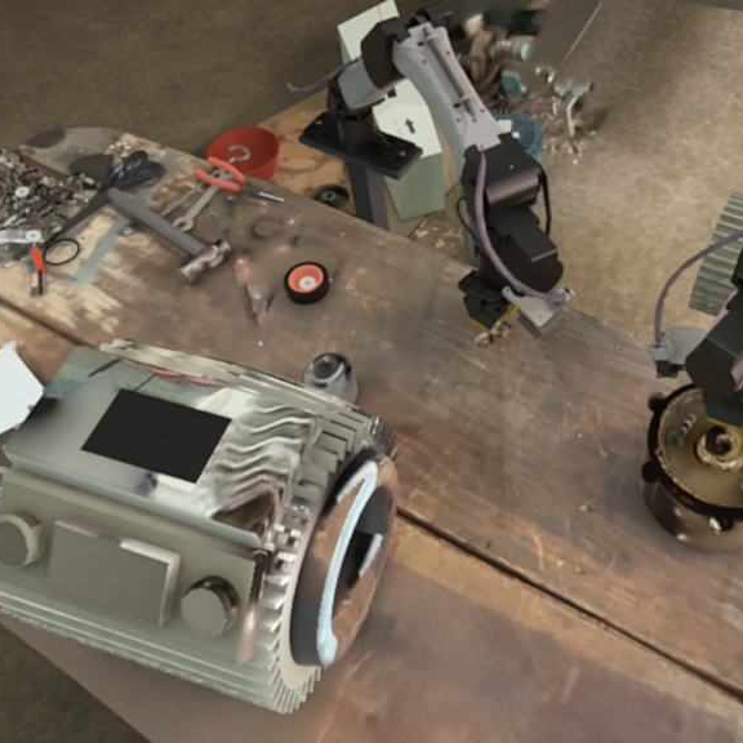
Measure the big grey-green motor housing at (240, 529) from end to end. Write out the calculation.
True size ~ 38.9 cm
Opposite edges: (2, 445), (378, 578)
Size in the image = sqrt((378 - 2)**2 + (578 - 445)**2) = 399 px
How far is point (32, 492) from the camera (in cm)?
69.1
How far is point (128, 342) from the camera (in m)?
0.834
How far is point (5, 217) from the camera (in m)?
1.327
